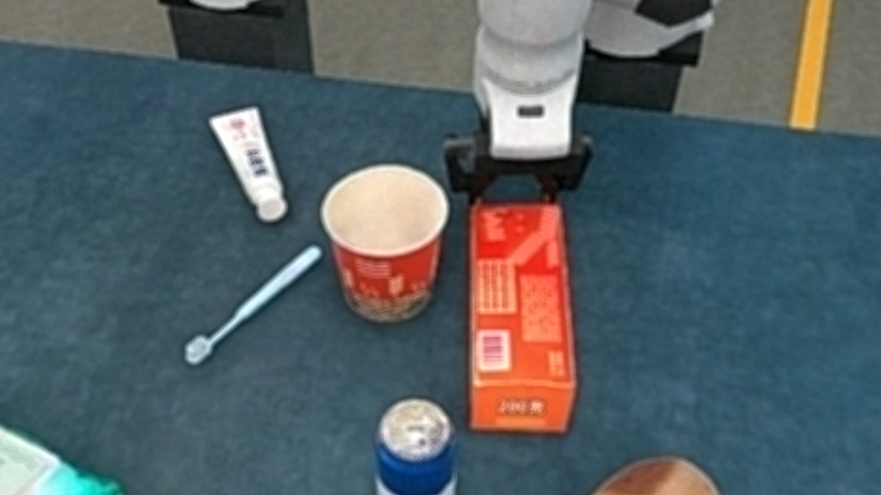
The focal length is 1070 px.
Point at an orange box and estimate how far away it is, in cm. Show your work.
Pixel: (501, 268)
Edge pixels: (471, 317), (569, 317)
Span in pixels = 569 - 471 = 98 px
Real span: about 8.9 cm
Depth = focal length * real span / span in pixels = 1070 * 8.9 / 98 = 97.2 cm
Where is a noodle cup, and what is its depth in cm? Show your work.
Pixel: (400, 245)
Edge pixels: (372, 167), (416, 314)
Span in pixels = sqrt((416 - 372)^2 + (314 - 167)^2) = 153 px
Real span: about 14.7 cm
Depth = focal length * real span / span in pixels = 1070 * 14.7 / 153 = 102.8 cm
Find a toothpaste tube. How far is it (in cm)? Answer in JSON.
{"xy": [249, 138], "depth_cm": 118.3}
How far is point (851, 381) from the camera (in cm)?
96.7
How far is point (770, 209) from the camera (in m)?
1.093
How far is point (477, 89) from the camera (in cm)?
92.1
